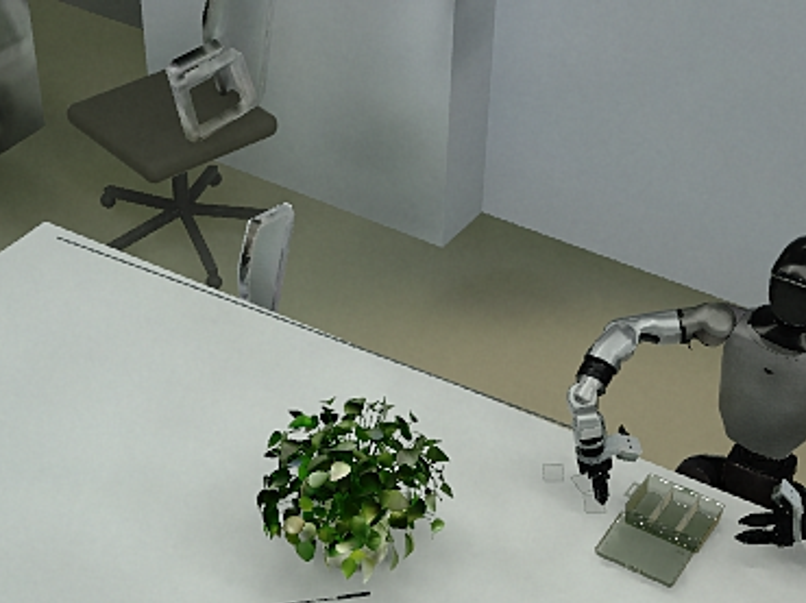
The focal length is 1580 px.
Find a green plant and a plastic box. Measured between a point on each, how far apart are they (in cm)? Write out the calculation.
Green plant: pixel (367, 495), depth ~ 288.1 cm
Plastic box: pixel (626, 540), depth ~ 299.5 cm
Difference in the image plane ~ 49.7 cm
Depth difference = 299.5 - 288.1 = 11.4 cm
Straight-line distance = sqrt(difference in the image plane**2 + depth difference**2) = sqrt(49.7**2 + 11.4**2) = 51.0 cm
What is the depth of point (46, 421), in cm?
324.7
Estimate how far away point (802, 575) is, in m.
2.966
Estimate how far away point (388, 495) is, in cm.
277.9
